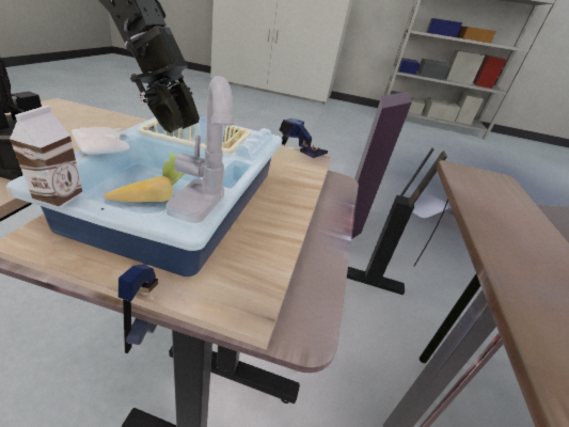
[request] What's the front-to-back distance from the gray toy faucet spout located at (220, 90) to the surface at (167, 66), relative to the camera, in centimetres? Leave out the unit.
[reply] 5.5
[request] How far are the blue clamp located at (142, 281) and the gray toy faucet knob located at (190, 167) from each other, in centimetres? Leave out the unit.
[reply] 14.9
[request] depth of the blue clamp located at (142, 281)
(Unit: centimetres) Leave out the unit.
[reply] 36.2
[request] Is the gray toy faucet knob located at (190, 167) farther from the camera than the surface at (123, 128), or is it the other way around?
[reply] surface at (123, 128)
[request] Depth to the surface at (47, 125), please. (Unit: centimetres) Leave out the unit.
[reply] 32.7
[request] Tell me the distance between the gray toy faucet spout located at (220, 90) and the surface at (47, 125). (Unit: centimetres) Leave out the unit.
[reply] 19.4
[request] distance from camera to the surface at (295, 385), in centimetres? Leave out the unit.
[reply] 97.6
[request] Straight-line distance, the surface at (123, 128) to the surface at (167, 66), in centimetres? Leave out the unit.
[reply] 59.9
